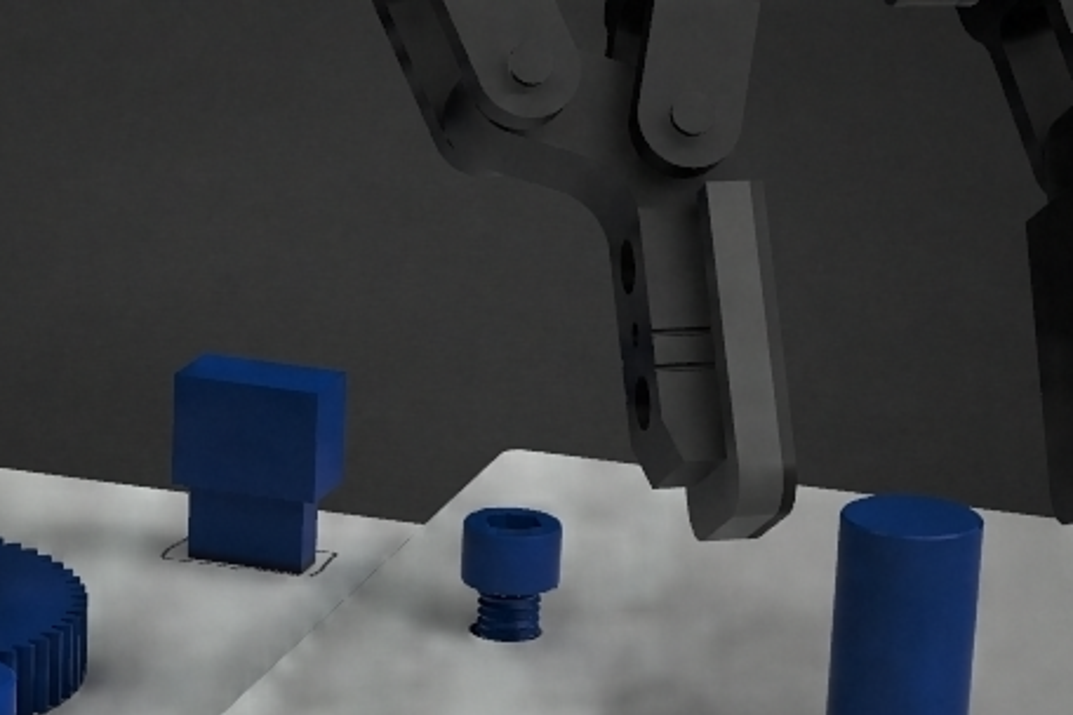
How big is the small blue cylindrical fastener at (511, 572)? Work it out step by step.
True size ~ 1.7 cm
Endpoints: (511, 508), (511, 642)
Size in the image = 642 - 508 = 134 px
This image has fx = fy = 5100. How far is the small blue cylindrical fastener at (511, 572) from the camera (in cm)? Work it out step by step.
Distance = focal length * true size / size in the image = 5100 * 1.7 / 134 = 64.7 cm
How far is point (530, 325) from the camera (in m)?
0.852
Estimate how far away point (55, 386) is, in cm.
81.0
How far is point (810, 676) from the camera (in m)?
0.626
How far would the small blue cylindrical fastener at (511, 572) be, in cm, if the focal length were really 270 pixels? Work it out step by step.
Distance = focal length * true size / size in the image = 270 * 1.7 / 134 = 3.4 cm
